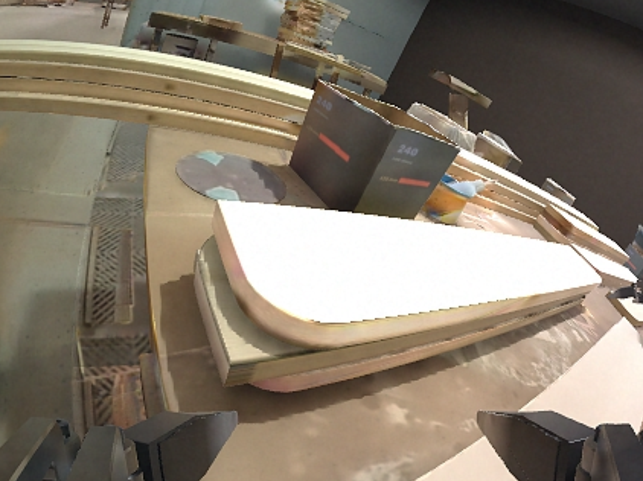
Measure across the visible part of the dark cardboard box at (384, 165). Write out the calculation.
True span: about 17.5 cm
Edges: (298, 135), (437, 184)
Apparent span = sqrt((437 - 298)^2 + (184 - 135)^2) = 147 px
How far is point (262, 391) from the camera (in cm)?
17.4
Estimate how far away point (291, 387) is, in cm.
17.5
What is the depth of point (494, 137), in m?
0.987
